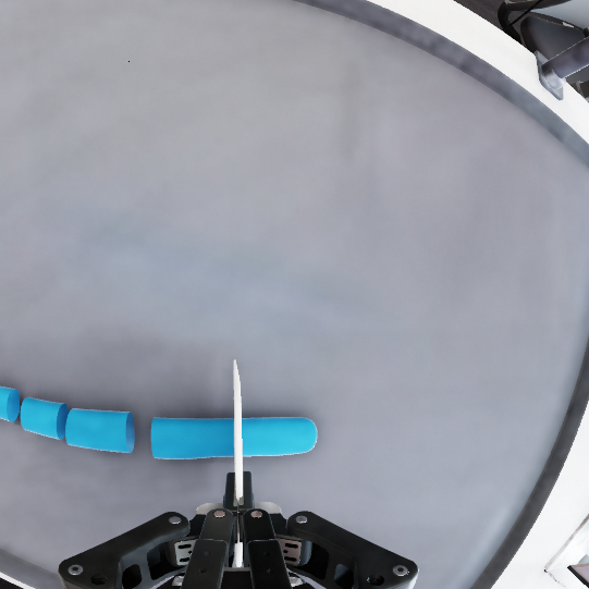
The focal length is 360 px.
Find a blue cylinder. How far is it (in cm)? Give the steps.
Position in the image: (294, 434)
Edges: (279, 416), (279, 455)
Size in the image = 455 - 416 = 39 px
Physical size ~ 2.7 cm
Distance = focal length * physical size / size in the image = 360 * 2.7 / 39 = 24.9 cm
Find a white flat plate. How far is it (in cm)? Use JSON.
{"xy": [236, 444], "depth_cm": 15.6}
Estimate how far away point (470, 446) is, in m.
0.268
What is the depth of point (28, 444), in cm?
25.1
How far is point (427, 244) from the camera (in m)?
0.246
